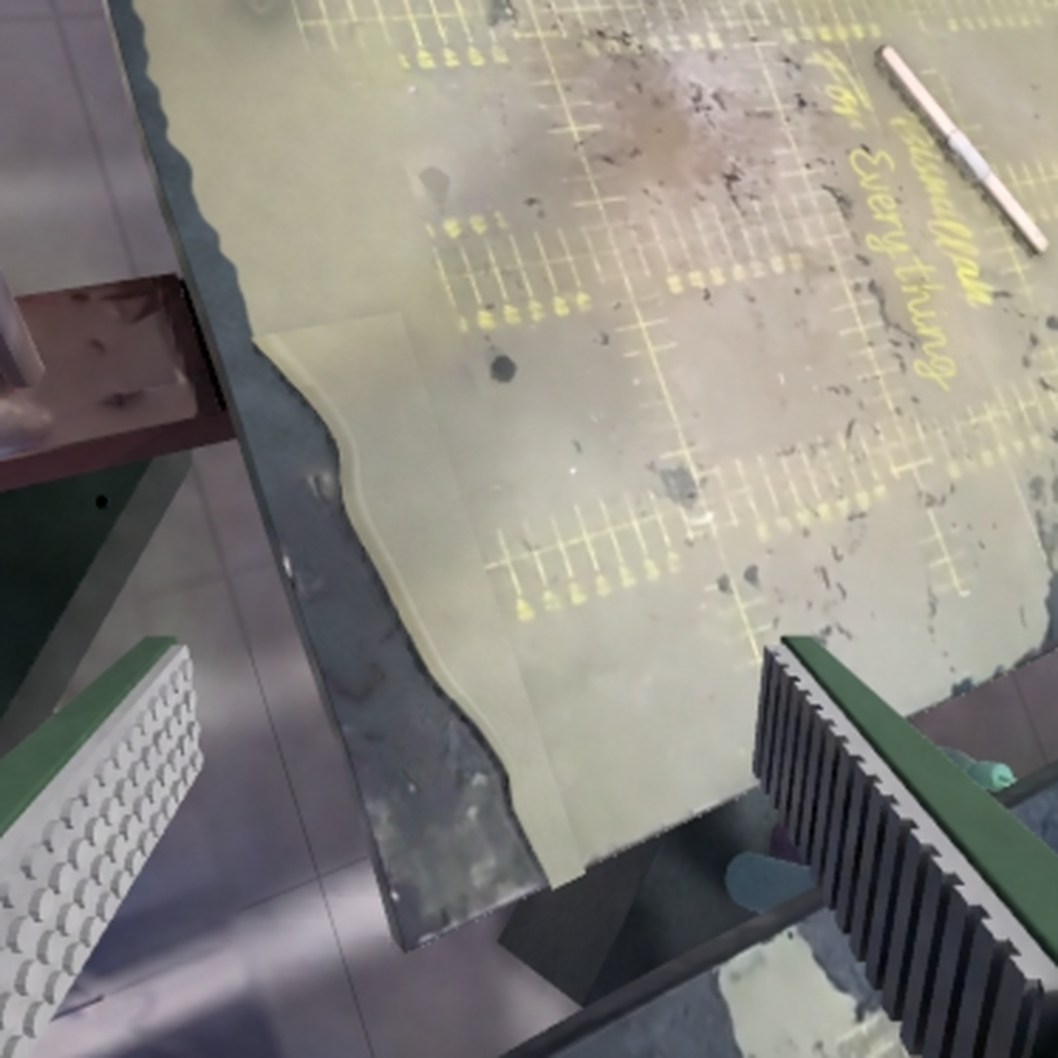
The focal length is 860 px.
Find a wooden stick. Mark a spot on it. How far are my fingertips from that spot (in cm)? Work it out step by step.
Where the fingertips would meet: at (479, 670), depth: about 14.7 cm
Wooden stick: at (946, 128), depth: about 40.3 cm
Ahead = object depth - fingertip depth = 40.3 - 14.7 = 25.6 cm
Right of the fingertips: about 21.8 cm
Down from the fingertips: about -21.7 cm
Total distance = sqrt(ahead^2 + right^2 + down^2) = sqrt(25.6^2 + 21.8^2 + (-21.7)^2) = 40.0 cm
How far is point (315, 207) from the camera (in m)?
0.299
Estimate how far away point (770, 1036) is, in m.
0.294
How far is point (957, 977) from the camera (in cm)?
7.7
